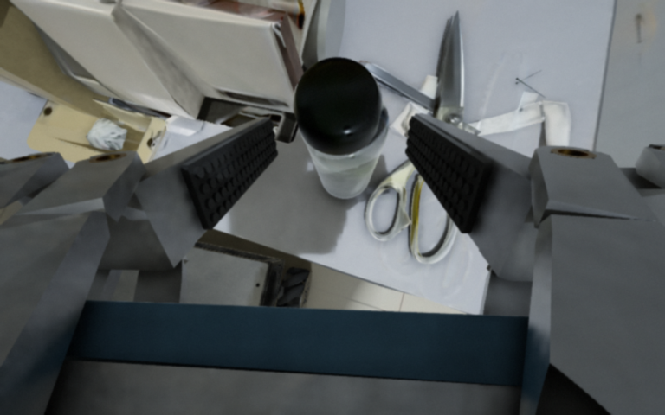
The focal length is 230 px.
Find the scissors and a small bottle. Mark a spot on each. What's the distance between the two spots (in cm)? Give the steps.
Scissors: at (449, 69), depth ≈ 20.8 cm
Small bottle: at (336, 180), depth ≈ 14.6 cm
Gap in the image plane ≈ 15.0 cm
Depth gap = 20.8 - 14.6 = 6.2 cm
Straight-line distance = √(gap in the image plane² + depth gap²) = √(15.0² + 6.2²) = 16.2 cm
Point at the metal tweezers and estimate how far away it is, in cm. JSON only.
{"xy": [416, 97], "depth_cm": 21.2}
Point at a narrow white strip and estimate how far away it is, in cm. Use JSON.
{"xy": [557, 136], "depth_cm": 20.0}
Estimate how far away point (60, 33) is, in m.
0.153
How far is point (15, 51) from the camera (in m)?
0.172
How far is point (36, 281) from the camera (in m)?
0.018
